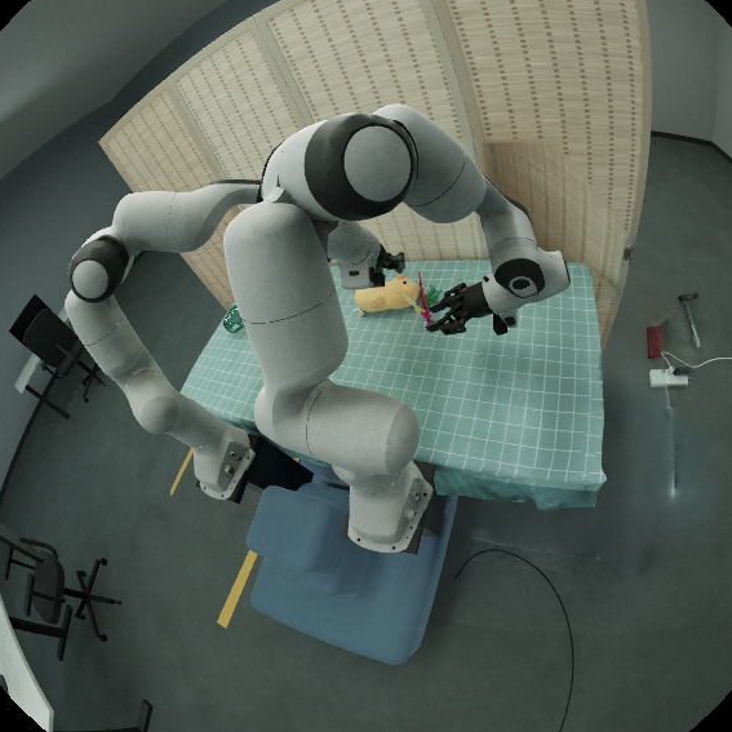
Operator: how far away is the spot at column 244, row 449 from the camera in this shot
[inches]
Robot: 35.0 inches
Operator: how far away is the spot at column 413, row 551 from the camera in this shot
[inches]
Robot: 24.4 inches
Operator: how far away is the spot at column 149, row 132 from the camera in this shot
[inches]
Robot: 36.7 inches
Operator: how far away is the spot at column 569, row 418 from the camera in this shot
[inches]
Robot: 26.8 inches
